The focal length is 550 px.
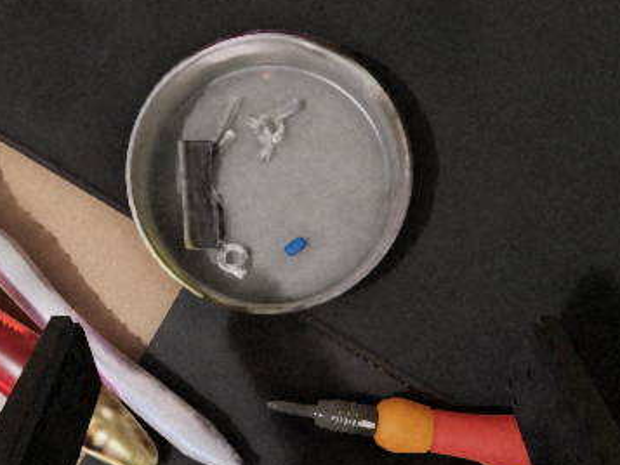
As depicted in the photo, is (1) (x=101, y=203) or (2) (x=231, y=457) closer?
(2) (x=231, y=457)

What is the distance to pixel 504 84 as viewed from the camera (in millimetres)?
197

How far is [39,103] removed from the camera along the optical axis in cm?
19.2

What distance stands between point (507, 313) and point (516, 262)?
0.057 feet

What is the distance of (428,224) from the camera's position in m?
0.189

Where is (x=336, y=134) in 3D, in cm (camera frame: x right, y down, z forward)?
(0.9, -3.3, 19.1)

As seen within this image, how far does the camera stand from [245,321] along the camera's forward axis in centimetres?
18.3

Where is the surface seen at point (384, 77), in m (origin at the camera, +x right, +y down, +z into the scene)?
(0.026, -0.053, 0.196)

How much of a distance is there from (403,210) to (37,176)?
0.411 feet

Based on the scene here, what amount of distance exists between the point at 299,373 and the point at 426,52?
11.9 centimetres

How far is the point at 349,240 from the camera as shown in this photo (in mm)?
186

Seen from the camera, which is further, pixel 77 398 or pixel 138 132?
pixel 138 132

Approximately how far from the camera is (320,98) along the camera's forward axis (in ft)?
0.632

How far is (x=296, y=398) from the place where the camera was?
7.10 inches

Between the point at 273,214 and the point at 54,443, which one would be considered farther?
the point at 273,214

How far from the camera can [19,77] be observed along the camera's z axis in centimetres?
19.3

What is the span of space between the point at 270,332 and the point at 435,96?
99mm

